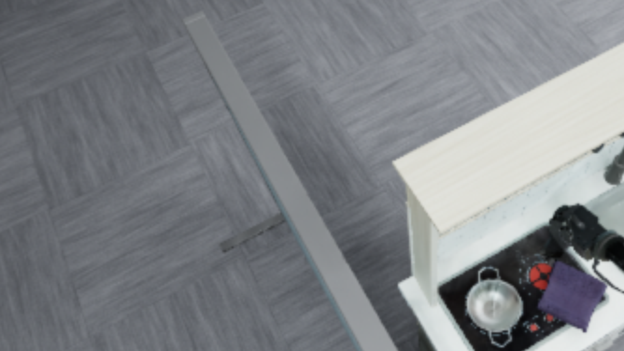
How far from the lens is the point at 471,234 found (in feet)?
3.433

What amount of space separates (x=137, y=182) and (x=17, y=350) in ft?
2.016

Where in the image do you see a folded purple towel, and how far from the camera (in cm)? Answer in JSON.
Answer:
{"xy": [572, 284], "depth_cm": 98.6}

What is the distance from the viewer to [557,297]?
981 millimetres

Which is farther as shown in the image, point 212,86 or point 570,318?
point 212,86

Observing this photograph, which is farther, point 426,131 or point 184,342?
point 426,131

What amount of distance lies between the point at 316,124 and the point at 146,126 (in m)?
0.618

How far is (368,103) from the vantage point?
2.100m

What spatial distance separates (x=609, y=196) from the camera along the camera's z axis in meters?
1.082

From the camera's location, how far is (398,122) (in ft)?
6.681

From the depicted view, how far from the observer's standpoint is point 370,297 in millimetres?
1731

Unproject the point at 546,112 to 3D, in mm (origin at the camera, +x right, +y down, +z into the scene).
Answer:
(304, -83, 708)

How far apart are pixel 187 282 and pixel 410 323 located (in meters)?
0.707

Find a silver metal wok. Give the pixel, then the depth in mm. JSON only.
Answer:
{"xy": [486, 301], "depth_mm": 1021}

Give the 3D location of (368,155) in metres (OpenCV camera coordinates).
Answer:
(0.201, -0.069, 1.988)

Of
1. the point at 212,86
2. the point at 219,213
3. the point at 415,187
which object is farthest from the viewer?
the point at 212,86

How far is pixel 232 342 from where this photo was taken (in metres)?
1.746

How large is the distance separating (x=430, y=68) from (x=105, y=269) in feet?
4.301

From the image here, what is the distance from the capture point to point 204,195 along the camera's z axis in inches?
79.73
